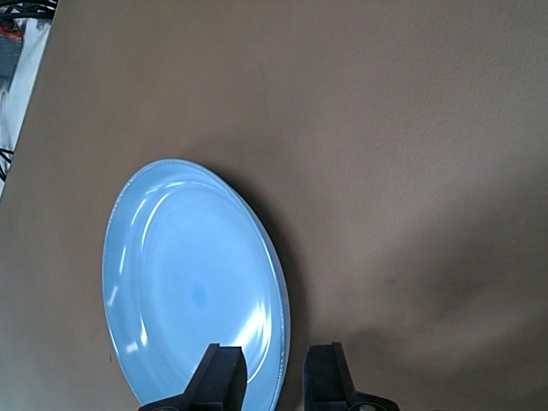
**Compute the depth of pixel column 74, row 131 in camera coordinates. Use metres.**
Approx. 0.40 m

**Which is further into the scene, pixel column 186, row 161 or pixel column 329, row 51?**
Pixel column 186, row 161

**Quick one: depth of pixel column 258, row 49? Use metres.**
Approx. 0.23 m

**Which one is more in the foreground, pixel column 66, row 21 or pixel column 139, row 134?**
Pixel column 139, row 134

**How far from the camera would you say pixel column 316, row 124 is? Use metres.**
Approx. 0.20 m

